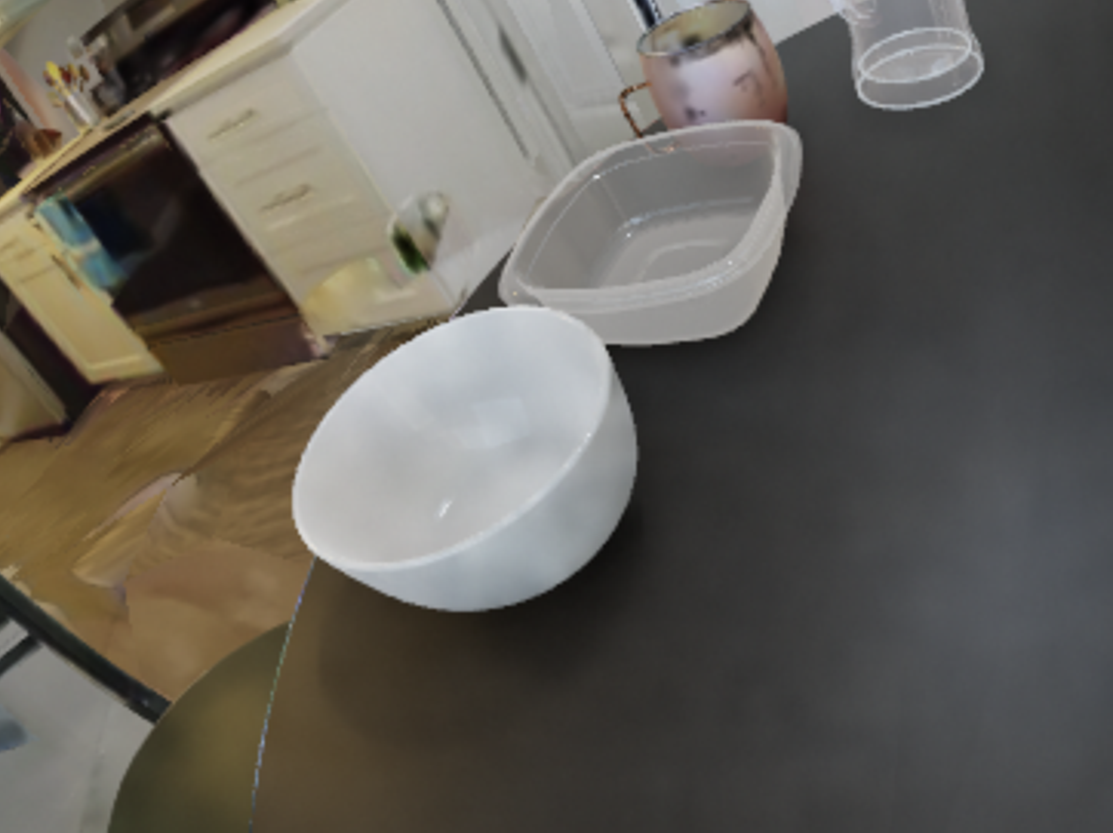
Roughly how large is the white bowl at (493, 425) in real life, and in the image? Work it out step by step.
Physical span ≈ 14.7 cm
Edges: (311, 549), (623, 392)
Span in the image = sqrt((623 - 311)^2 + (549 - 392)^2) = 349 px
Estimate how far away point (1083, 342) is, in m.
0.288
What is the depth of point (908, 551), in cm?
27.2
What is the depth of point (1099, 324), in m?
0.289
